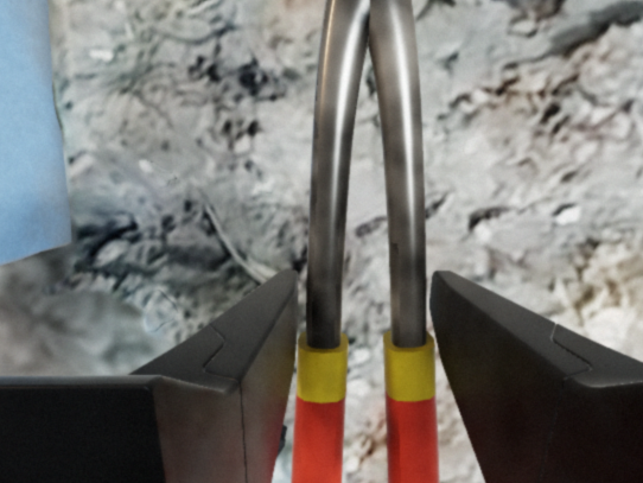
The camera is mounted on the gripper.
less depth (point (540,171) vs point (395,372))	Point (395,372).
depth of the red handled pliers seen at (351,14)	8.8 cm.
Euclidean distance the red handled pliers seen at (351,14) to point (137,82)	27.2 cm.
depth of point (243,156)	32.2 cm.
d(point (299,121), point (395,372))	24.0 cm.
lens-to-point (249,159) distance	32.3 cm.
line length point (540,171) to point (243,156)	21.0 cm.
